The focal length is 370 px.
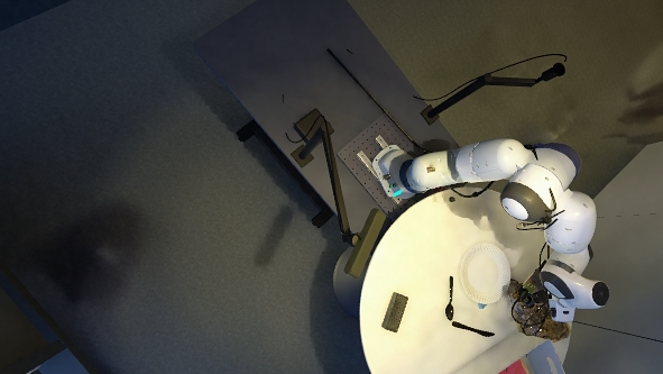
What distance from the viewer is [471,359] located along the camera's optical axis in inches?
50.87

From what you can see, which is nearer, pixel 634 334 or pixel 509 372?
pixel 509 372

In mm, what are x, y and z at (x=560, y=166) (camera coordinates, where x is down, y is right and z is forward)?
(-47, 529, 835)

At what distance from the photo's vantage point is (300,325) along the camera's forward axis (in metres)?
2.23

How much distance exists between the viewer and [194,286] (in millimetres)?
2121

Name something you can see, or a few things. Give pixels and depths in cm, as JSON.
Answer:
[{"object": "dark gray block", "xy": [393, 325], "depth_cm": 121.2}, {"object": "white plate", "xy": [489, 279], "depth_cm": 135.8}]

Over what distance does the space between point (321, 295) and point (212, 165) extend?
1024 millimetres

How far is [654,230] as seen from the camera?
2.12 metres

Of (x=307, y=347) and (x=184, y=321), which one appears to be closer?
(x=184, y=321)

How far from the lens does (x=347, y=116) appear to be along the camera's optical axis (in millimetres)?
1527

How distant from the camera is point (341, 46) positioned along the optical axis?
5.116 ft

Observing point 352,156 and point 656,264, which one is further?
point 656,264

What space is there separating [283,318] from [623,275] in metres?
1.95

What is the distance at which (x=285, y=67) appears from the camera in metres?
1.49

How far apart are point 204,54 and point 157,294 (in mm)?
1353

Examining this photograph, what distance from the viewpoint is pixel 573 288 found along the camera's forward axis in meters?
1.03

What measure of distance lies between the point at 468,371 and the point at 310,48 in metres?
1.34

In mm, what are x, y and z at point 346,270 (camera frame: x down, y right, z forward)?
(196, 35, 864)
